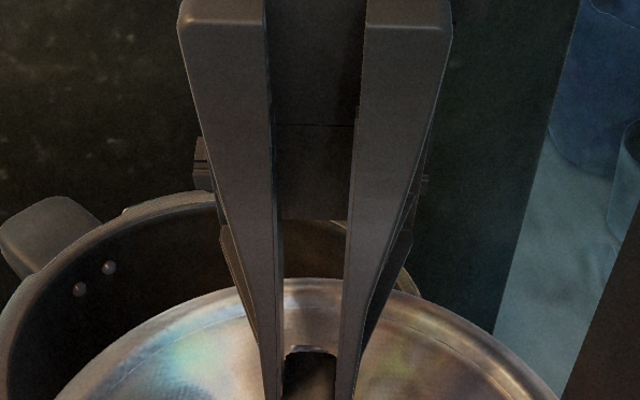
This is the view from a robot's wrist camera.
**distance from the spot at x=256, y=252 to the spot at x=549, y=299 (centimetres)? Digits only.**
170.0

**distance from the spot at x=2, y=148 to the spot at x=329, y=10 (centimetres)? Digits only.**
57.5

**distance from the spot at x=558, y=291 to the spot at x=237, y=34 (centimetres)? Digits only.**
175.6

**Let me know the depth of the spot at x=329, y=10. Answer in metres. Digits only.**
0.188

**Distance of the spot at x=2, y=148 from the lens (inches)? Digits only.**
27.0

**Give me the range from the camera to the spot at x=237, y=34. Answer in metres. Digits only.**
0.179

